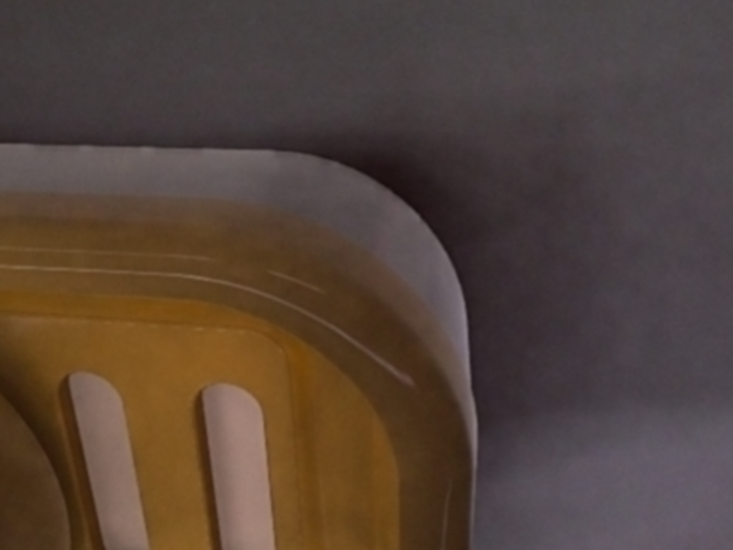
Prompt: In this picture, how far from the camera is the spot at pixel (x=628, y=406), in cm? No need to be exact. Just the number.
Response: 11

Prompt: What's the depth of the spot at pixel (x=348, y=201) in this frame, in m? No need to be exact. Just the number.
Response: 0.08

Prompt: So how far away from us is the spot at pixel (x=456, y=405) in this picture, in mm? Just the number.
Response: 64

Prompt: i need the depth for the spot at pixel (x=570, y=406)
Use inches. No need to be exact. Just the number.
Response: 5

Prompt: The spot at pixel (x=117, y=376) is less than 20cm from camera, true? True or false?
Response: True

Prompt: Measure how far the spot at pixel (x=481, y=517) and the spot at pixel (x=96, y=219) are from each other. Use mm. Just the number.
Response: 86

